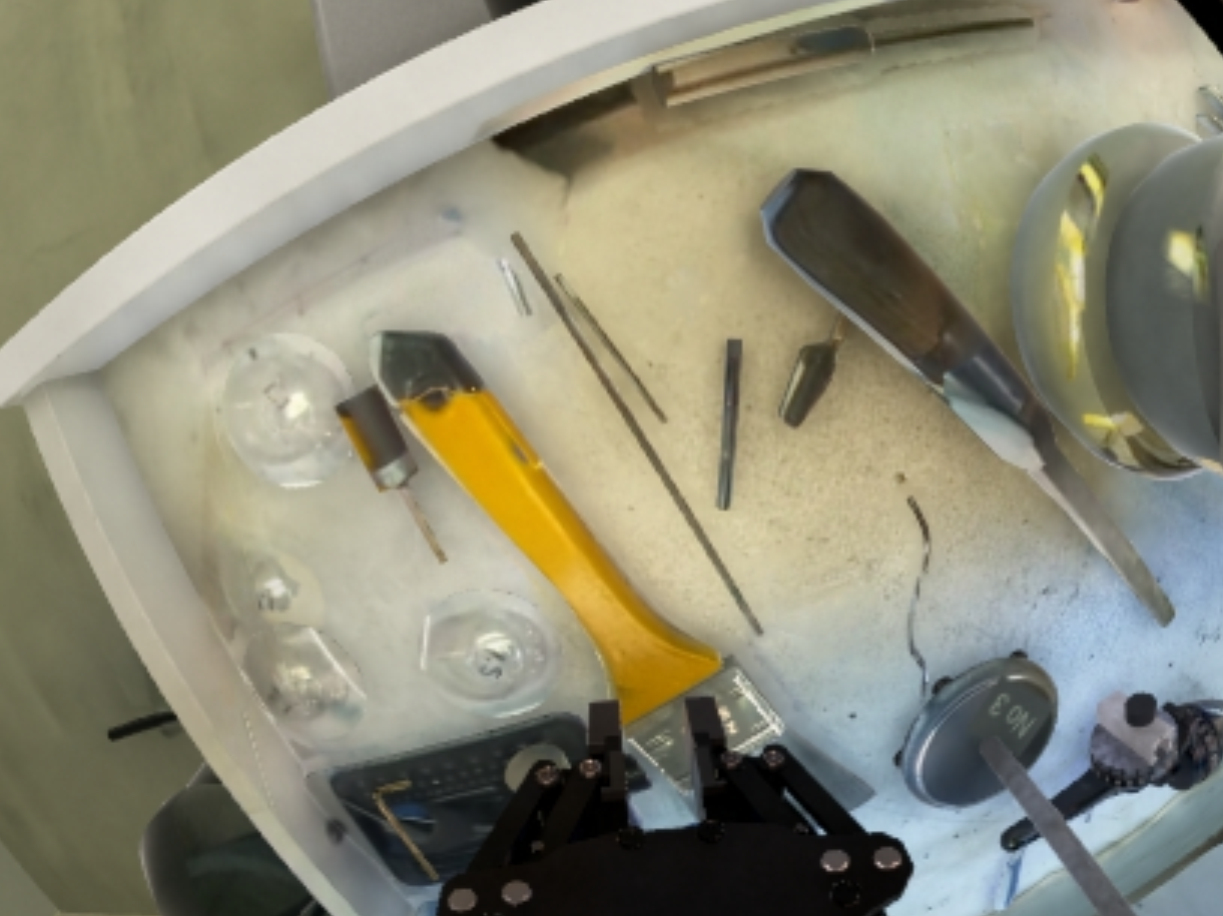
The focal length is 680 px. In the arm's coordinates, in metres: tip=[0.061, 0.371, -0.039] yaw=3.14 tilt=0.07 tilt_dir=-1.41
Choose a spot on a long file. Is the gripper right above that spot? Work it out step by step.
Long file: pixel (890, 313)
Where the gripper would land: (644, 655)
Error right in the picture: about 0.070 m
Error up in the picture: about 0.105 m
Picture right, in the arm's axes = (cos(yaw), sin(yaw)) = (cos(3.14), sin(3.14)) = (-1.000, 0.002)
Picture up, in the arm's axes = (-sin(yaw), cos(yaw)) = (-0.002, -1.000)
Move = error right * picture right + error up * picture up = 0.070 * (-1.000, 0.002) + 0.105 * (-0.002, -1.000) = (-0.070, -0.105) m
New position = tip + move = (0.061, 0.371) + (-0.070, -0.105) = (-0.009, 0.266) m
Length of the move = sqrt((-0.070)^2 + (-0.105)^2) = 0.126 m
Lined up (within 0.02 m)? 0.126 >= 0.02, so no
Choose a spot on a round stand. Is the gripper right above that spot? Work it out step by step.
Round stand: pixel (984, 725)
Where the gripper would land: (644, 655)
Error right in the picture: about 0.131 m
Error up in the picture: about -0.046 m
Picture right, in the arm's axes = (cos(yaw), sin(yaw)) = (cos(3.14), sin(3.14)) = (-1.000, 0.002)
Picture up, in the arm's axes = (-sin(yaw), cos(yaw)) = (-0.002, -1.000)
Move = error right * picture right + error up * picture up = 0.131 * (-1.000, 0.002) + (-0.046) * (-0.002, -1.000) = (-0.131, 0.046) m
New position = tip + move = (0.061, 0.371) + (-0.131, 0.046) = (-0.070, 0.417) m
Length of the move = sqrt((-0.131)^2 + 0.046^2) = 0.139 m
Lined up (within 0.02 m)? 0.139 >= 0.02, so no
